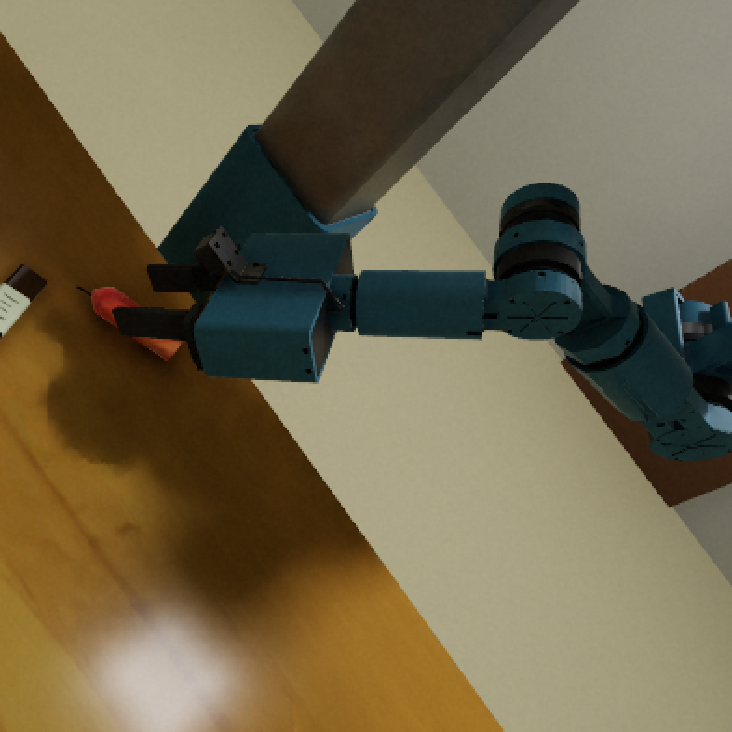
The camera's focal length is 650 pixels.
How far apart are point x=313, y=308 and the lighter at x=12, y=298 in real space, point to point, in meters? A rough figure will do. approx 0.23 metres
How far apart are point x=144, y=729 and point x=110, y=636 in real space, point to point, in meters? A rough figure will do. approx 0.06 metres
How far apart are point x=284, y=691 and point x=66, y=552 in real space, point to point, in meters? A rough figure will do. approx 0.19 metres
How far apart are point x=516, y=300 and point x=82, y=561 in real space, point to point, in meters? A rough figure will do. approx 0.34 metres
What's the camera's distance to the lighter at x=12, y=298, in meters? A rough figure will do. Estimated at 0.47 metres.
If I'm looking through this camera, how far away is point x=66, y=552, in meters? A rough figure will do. About 0.41 metres.
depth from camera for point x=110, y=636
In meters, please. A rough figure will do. Its depth is about 0.40 metres.
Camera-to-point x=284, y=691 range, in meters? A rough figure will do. 0.47 metres or so.
